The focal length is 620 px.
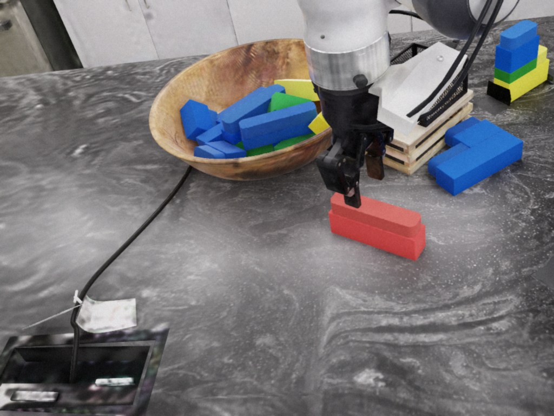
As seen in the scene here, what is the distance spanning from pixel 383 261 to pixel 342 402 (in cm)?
20.8

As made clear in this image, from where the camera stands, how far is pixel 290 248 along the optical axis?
857mm

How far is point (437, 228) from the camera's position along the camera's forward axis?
83.5cm

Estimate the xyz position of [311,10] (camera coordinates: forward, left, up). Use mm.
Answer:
(594, -34, 190)

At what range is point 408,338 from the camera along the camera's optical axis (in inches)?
28.24

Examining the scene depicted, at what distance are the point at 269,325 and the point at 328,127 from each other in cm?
32.8

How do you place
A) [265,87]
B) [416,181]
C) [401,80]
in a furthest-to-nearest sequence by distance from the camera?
[265,87] > [416,181] > [401,80]

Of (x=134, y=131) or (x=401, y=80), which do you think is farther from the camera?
(x=134, y=131)

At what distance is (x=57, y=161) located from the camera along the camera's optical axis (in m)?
1.120

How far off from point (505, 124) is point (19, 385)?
796 mm

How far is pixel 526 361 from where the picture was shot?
66.9cm

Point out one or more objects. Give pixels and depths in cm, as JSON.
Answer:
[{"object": "red building block", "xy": [377, 230], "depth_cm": 80.3}, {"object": "blue building block", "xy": [487, 156], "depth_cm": 87.5}, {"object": "yellow brick", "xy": [519, 86], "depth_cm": 100.0}]

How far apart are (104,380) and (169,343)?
8.8cm

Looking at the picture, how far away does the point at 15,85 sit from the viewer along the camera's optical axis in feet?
4.517

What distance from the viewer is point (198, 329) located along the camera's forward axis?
78.1 cm

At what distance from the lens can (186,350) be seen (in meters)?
0.761

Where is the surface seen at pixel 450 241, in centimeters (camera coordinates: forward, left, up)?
(81.4, -22.9, -4.5)

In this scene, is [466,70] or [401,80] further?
[401,80]
